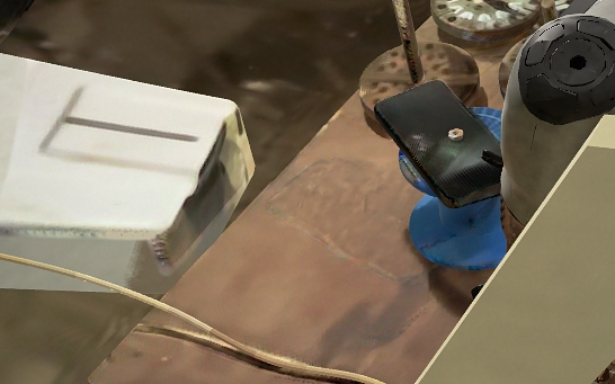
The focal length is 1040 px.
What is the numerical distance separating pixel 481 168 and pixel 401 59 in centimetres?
34.6

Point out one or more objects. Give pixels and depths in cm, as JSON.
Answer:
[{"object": "beige cable", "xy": [148, 301], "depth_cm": 106.2}, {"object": "slotted disc", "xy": [478, 6], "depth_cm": 134.5}, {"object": "black phone", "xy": [427, 151], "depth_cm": 101.2}]

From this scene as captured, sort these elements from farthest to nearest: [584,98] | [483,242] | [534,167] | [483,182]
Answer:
[483,242] → [483,182] → [534,167] → [584,98]

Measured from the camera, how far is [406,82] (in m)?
1.257

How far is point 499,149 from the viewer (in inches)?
39.19

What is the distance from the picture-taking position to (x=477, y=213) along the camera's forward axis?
3.410 ft

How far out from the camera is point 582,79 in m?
0.587

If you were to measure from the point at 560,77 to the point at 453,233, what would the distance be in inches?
19.32

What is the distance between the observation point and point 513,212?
69.2cm

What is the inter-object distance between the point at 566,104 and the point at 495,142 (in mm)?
420

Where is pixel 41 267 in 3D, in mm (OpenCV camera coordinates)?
(-280, 79, 1098)

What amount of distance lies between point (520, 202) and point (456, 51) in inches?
24.82

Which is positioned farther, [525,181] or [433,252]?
[433,252]

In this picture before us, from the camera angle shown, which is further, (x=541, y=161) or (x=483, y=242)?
(x=483, y=242)

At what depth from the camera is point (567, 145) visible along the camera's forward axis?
0.596m

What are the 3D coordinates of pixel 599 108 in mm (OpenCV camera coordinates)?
(165, -47, 580)

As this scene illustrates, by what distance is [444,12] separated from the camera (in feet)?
4.411

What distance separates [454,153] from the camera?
1.002 m
